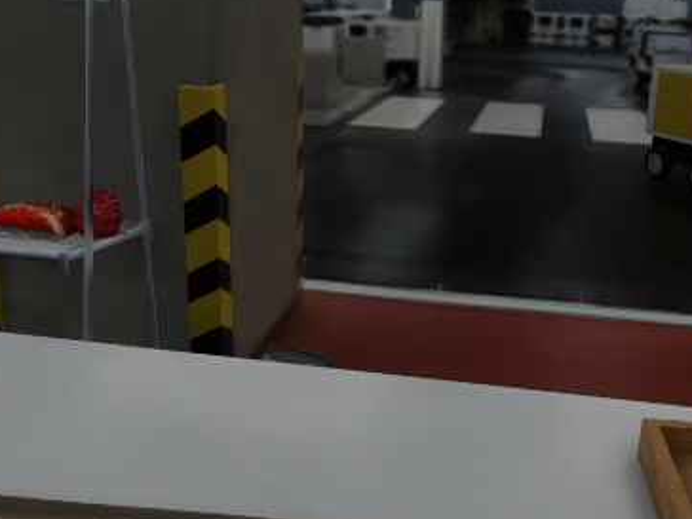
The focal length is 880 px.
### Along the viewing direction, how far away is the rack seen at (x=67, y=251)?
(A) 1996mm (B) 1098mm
(A)

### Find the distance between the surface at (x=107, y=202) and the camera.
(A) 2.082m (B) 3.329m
(A)

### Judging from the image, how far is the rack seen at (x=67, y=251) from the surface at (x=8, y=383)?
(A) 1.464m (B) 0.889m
(A)

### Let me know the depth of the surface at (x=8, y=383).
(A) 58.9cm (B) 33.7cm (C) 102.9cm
(A)

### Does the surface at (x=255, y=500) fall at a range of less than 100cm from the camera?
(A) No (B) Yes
(B)

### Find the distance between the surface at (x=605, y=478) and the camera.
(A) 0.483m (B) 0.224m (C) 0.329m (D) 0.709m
(A)

